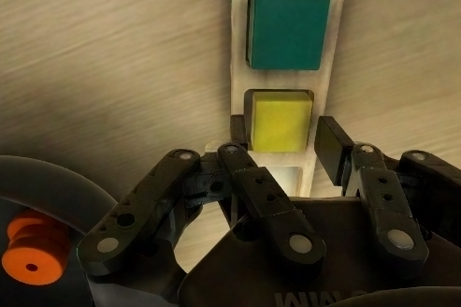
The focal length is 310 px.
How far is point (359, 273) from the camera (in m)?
0.075
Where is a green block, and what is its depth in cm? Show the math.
Location: (292, 45)
Endpoints: (248, 29), (325, 33)
Size in the image = sqrt((325 - 248)^2 + (33 - 29)^2) = 77 px
Real size: about 3.7 cm
Depth = focal length * real size / size in the image = 310 * 3.7 / 77 = 14.9 cm
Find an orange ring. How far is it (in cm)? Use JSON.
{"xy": [22, 263], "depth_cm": 19.7}
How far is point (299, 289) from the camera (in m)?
0.070
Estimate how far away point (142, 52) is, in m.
0.170
